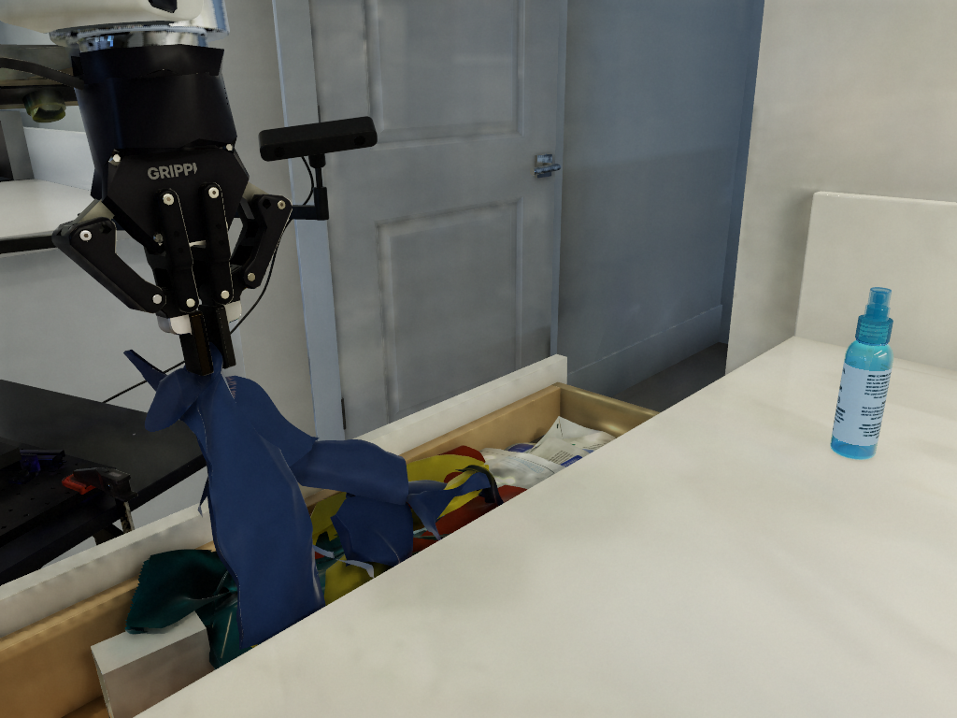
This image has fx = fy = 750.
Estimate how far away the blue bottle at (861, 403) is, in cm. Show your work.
Actual span ≈ 10.3 cm
Edge pixels: (852, 458), (875, 321)
Apparent span = √((875 − 852)² + (458 − 321)²) = 139 px
Depth = focal length × actual span ÷ apparent span = 750 × 10.3 ÷ 139 = 55.6 cm
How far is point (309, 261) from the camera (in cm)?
181.4
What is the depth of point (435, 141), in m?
2.00
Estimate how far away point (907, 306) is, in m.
0.73
